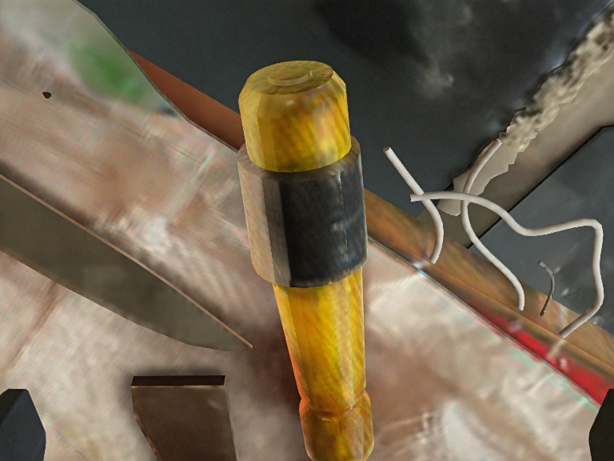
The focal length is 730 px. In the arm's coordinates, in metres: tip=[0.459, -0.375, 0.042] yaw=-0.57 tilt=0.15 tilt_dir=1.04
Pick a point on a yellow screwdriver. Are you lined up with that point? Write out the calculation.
Yellow screwdriver: pixel (308, 127)
Where the gripper would land: (316, 282)
Error right in the picture ≈ -0.002 m
Error up in the picture ≈ 0.033 m
Picture right, in the arm's axes = (cos(yaw), sin(yaw)) = (cos(-0.57), sin(-0.57)) = (0.842, -0.540)
Picture up, in the arm's axes = (-sin(yaw), cos(yaw)) = (0.540, 0.842)
Move = error right * picture right + error up * picture up = -0.002 * (0.842, -0.540) + 0.033 * (0.540, 0.842) = (0.016, 0.029) m
New position = tip + move = (0.459, -0.375) + (0.016, 0.029) = (0.475, -0.346) m
Length of the move = sqrt(0.016^2 + 0.029^2) = 0.033 m
Lined up (within 0.02 m)? 0.033 >= 0.02, so no
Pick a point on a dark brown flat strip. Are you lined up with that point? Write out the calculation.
Dark brown flat strip: pixel (202, 425)
Where the gripper would land: (316, 282)
Error right in the picture ≈ -0.029 m
Error up in the picture ≈ -0.058 m
Picture right, in the arm's axes = (cos(yaw), sin(yaw)) = (cos(-0.57), sin(-0.57)) = (0.842, -0.540)
Picture up, in the arm's axes = (-sin(yaw), cos(yaw)) = (0.540, 0.842)
Move = error right * picture right + error up * picture up = -0.029 * (0.842, -0.540) + (-0.058) * (0.540, 0.842) = (-0.056, -0.033) m
New position = tip + move = (0.459, -0.375) + (-0.056, -0.033) = (0.403, -0.408) m
Length of the move = sqrt((-0.056)^2 + (-0.033)^2) = 0.065 m
Lined up (within 0.02 m)? 0.065 >= 0.02, so no
